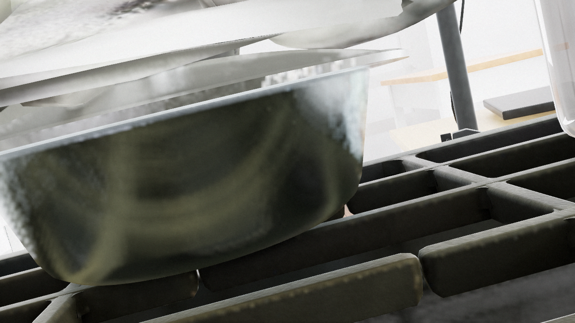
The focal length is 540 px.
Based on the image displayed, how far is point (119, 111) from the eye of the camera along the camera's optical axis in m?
0.12

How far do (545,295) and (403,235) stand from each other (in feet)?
0.33

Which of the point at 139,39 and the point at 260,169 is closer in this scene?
the point at 139,39

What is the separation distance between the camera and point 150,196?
14.8 cm

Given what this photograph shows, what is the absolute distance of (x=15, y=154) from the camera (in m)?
0.15

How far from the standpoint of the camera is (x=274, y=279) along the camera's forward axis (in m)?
0.29

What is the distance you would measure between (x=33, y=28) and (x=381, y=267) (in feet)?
0.31

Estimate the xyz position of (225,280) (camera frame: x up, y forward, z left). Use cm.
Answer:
(-4.0, 18.2, 2.1)

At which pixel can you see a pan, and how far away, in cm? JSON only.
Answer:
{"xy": [242, 204], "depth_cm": 15.6}

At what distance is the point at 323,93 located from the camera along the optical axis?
0.16 meters

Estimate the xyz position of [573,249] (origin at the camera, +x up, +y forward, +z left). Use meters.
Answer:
(-0.022, 0.136, -0.073)

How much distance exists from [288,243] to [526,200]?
7.6cm

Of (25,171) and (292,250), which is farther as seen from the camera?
(292,250)

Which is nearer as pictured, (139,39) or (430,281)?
(139,39)

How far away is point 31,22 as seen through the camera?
108 mm

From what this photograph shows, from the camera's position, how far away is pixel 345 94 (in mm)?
173

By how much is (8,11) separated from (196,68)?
0.177 feet

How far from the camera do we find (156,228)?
0.15m
